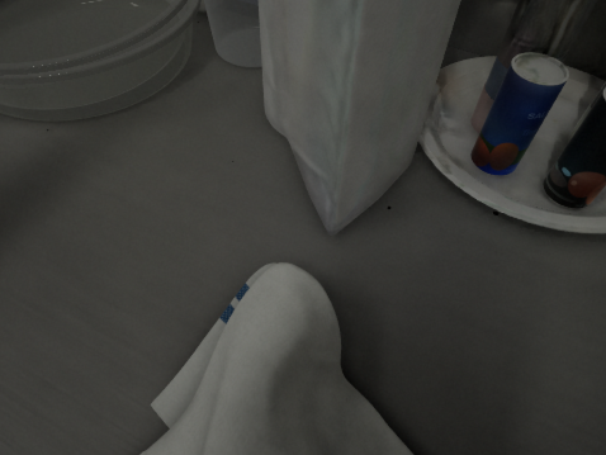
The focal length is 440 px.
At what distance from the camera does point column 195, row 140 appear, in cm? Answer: 38.7
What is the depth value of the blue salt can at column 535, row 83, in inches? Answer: 11.6
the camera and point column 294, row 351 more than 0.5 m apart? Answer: no
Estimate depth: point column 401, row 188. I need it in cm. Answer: 35.8
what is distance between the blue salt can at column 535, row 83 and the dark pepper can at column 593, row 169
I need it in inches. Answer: 3.1
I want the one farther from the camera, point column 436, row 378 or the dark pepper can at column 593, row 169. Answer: dark pepper can at column 593, row 169
